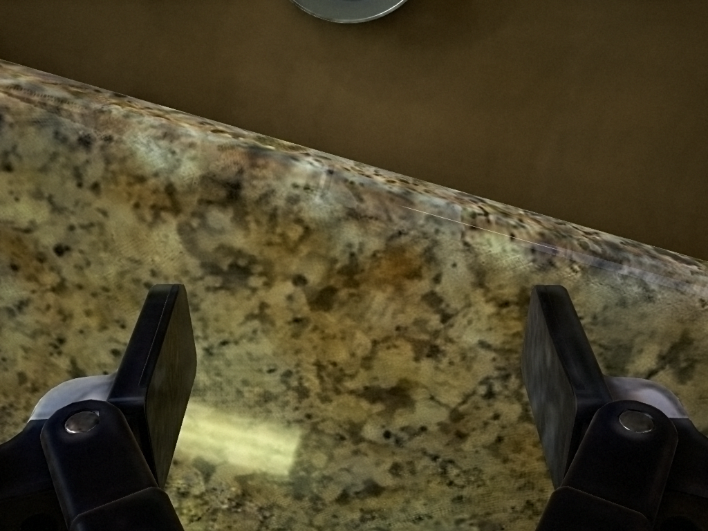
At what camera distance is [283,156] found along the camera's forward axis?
0.257 metres

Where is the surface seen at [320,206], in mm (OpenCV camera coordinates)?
(-11, -19, 254)

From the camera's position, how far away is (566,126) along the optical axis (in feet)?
1.235

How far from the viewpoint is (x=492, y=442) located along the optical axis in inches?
11.61

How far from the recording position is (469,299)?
0.266 metres

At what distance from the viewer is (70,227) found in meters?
0.260

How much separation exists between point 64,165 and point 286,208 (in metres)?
0.071

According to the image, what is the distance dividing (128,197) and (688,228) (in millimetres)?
282

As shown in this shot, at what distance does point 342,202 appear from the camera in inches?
10.00

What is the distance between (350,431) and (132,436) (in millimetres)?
188

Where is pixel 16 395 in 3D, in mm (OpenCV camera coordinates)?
(-126, 49, 295)

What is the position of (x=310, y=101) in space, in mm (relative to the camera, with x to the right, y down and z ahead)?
(-21, -79, 377)

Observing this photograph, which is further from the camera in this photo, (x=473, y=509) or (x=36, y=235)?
(x=473, y=509)

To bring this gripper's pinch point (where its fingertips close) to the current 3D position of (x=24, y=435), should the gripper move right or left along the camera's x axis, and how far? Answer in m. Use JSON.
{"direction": "left", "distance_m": 0.052}

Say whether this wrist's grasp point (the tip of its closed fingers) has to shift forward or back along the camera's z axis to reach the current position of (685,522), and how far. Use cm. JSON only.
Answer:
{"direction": "back", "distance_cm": 5.2}

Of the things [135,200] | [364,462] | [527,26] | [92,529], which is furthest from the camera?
[527,26]

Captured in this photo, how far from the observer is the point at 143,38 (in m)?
0.367

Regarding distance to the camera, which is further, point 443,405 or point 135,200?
point 443,405

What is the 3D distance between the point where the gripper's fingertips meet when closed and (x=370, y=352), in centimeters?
11.4

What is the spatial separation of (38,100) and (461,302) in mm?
151

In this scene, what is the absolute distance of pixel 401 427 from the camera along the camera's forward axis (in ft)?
0.964

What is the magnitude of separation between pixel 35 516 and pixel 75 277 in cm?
16.5

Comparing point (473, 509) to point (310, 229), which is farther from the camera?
point (473, 509)

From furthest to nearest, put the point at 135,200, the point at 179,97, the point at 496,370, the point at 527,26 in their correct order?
the point at 179,97, the point at 527,26, the point at 496,370, the point at 135,200

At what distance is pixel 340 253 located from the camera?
10.24 inches

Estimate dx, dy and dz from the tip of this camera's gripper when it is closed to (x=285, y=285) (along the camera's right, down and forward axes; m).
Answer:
(-0.024, -0.001, 0.100)

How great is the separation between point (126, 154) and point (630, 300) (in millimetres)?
172
